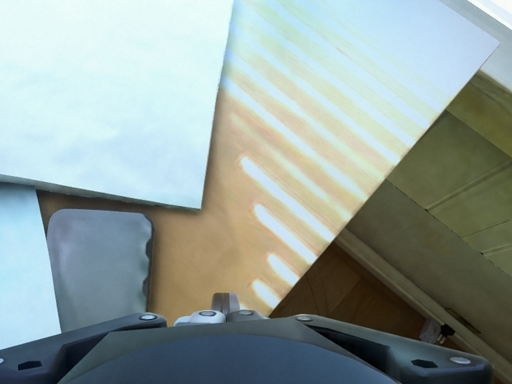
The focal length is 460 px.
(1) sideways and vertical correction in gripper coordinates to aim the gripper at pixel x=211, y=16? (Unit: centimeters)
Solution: 0.9 left, 17.0 up
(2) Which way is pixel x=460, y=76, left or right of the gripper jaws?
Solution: right
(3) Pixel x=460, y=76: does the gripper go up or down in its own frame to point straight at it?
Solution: up
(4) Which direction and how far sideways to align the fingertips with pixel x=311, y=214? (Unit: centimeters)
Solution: 5.4 right
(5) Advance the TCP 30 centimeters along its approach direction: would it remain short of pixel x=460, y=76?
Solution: No
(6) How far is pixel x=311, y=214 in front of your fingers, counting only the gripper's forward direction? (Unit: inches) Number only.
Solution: 3.6
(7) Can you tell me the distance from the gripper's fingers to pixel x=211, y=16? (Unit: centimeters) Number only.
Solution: 20.4
